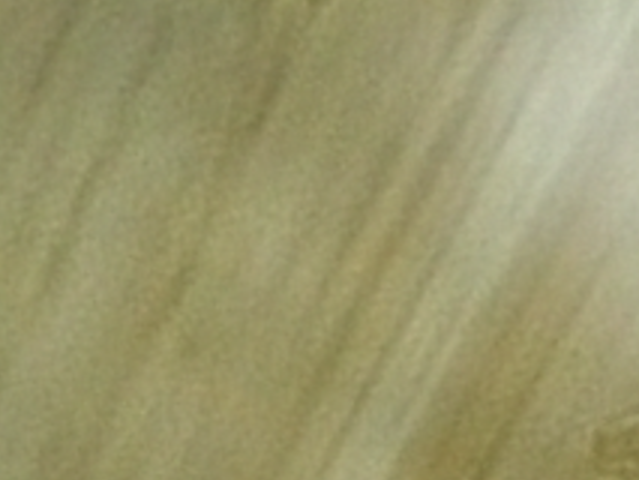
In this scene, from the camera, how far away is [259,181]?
0.929ft

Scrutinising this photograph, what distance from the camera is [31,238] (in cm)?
29.1

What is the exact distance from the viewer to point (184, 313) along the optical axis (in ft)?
0.955

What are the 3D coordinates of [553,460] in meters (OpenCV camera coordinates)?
(0.037, 0.035, 0.290)

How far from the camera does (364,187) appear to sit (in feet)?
0.922

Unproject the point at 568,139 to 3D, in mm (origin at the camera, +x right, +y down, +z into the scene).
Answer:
(38, -15, 275)

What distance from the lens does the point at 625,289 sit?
0.919ft

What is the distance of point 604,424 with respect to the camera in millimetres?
287

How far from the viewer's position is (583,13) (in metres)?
0.269

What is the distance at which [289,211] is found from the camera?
0.284 m

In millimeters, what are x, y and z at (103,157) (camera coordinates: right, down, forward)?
(-33, -13, 285)

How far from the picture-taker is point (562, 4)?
26.9cm
